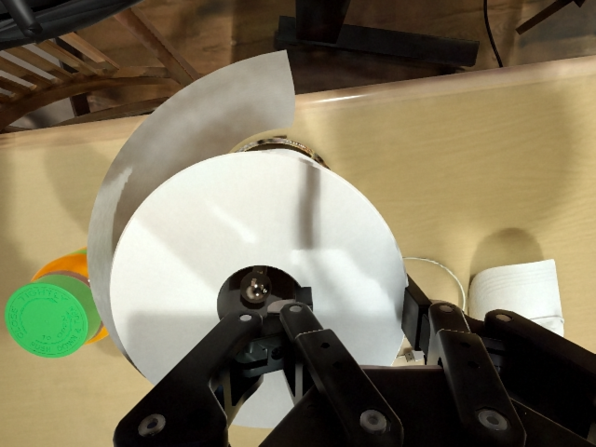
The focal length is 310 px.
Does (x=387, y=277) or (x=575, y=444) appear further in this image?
(x=387, y=277)

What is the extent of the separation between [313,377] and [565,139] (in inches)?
19.86

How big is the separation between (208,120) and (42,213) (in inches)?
15.08

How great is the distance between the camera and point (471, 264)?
1.473 feet

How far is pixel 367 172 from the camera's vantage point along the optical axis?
0.42 m

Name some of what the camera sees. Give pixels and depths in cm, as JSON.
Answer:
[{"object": "green jar lid", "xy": [46, 329], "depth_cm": 26.7}]

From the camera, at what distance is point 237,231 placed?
5.41 inches

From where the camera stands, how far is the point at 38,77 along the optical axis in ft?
1.84

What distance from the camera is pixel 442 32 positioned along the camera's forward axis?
108.6 cm

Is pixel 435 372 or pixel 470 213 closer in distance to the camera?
pixel 435 372

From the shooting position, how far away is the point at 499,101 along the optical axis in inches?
15.95

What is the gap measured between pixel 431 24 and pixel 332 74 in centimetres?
37.3

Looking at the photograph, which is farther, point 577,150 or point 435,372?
point 577,150

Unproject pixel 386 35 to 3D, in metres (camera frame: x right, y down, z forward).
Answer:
(0.284, -0.600, 1.006)

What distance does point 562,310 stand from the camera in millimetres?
464

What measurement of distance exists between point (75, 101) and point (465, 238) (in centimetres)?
124.0

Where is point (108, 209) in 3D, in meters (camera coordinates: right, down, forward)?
(-0.091, -0.007, 0.151)

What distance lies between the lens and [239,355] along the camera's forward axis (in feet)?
0.37
